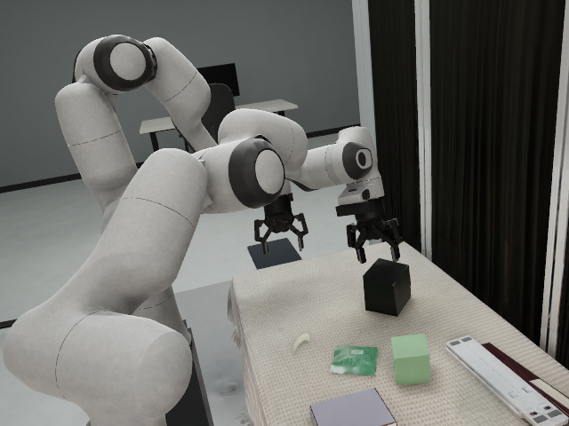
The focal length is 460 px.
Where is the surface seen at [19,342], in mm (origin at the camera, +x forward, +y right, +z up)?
(553, -315, -153)

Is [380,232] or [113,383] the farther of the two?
[380,232]

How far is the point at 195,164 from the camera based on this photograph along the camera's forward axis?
0.655 meters

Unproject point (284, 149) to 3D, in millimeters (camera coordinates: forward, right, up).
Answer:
(817, 1, 112)

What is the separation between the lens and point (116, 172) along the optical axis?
3.078ft

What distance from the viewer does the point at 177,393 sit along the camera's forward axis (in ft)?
1.670

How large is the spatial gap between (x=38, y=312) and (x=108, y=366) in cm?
14.7

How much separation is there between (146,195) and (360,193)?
0.580m

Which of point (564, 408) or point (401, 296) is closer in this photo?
point (564, 408)

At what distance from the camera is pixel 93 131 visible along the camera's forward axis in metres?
0.900

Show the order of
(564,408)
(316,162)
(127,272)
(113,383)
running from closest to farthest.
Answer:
1. (113,383)
2. (127,272)
3. (564,408)
4. (316,162)

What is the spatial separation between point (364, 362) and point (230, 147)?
570 mm

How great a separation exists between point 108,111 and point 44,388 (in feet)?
1.843

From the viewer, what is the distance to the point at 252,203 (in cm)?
69.5

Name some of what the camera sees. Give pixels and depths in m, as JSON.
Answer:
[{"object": "black box", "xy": [380, 287], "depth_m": 1.135}, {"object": "long white slab", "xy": [496, 374], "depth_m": 0.896}, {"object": "green packet", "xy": [356, 358], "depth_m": 1.004}, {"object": "green cube", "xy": [418, 366], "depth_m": 0.909}]

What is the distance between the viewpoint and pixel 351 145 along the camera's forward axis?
1.029 metres

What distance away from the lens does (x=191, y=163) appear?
0.651 meters

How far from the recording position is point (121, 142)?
0.944m
